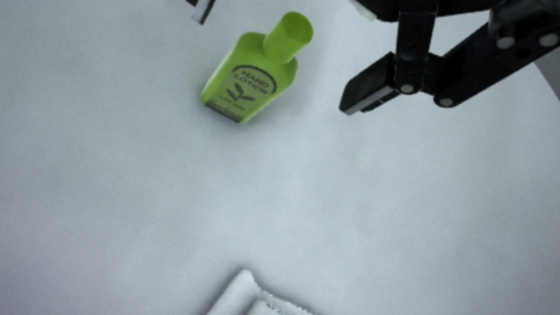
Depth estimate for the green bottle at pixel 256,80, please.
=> 236 millimeters.
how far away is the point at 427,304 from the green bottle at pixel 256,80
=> 261 millimeters.
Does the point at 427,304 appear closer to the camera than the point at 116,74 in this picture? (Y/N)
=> N.
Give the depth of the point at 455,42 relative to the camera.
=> 473 millimeters.
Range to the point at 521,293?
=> 413 millimeters.
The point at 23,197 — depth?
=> 223 millimeters.
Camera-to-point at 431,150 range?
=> 403 millimeters.
